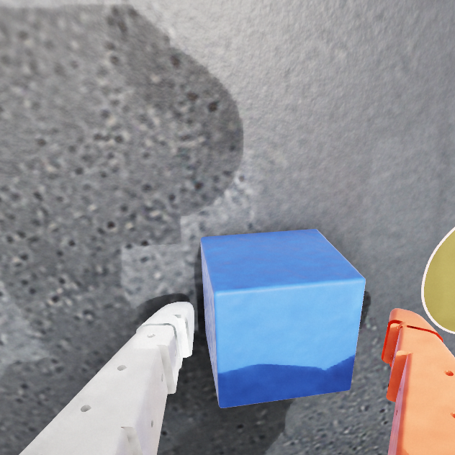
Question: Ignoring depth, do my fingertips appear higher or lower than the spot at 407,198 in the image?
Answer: The fingertips are lower in the image.

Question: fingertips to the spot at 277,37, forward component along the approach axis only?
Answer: It's 1.9 centimetres.

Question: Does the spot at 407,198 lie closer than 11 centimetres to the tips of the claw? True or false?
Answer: true

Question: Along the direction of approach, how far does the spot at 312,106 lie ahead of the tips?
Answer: The spot at 312,106 is 1.9 centimetres ahead.

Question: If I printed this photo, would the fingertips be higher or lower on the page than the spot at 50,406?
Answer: The fingertips are higher in the photo.

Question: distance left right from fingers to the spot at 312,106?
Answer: Estimate: 1.4 centimetres to the right.

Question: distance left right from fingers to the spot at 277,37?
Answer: Close to 0.6 centimetres to the right.

